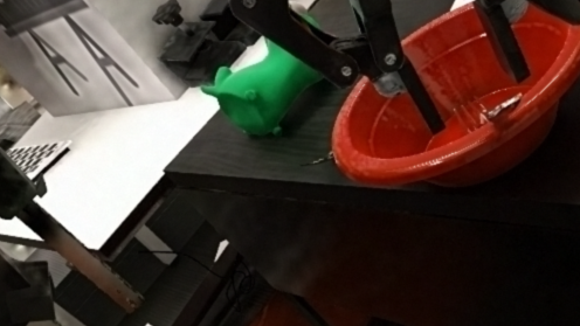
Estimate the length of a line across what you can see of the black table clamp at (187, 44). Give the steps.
Real span ~ 9.9 cm
Edges: (168, 67), (208, 21)
Span in the image = sqrt((208 - 168)**2 + (67 - 21)**2) = 61 px
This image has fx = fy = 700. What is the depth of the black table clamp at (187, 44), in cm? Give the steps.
Depth = focal length * real span / span in the image = 700 * 9.9 / 61 = 113.6 cm
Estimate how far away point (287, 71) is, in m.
0.610
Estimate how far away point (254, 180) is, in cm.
59.9
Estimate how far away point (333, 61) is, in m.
0.285
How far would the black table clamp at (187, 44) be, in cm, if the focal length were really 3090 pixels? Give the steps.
Depth = focal length * real span / span in the image = 3090 * 9.9 / 61 = 501.5 cm
